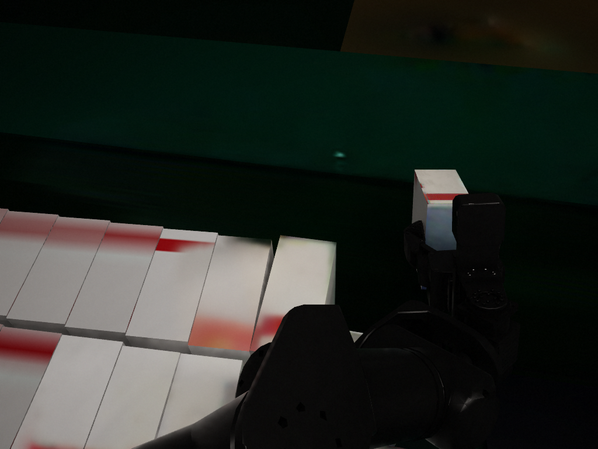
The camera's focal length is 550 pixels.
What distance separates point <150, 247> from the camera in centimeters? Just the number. 59.2
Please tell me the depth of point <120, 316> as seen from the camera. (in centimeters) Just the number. 54.0
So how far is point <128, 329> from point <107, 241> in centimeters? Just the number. 11.6
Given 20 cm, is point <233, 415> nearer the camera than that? no
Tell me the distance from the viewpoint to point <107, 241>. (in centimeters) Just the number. 59.9
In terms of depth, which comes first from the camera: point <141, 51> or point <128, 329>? point <128, 329>
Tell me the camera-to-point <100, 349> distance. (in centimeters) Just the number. 51.9
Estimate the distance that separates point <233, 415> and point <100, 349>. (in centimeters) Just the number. 30.5
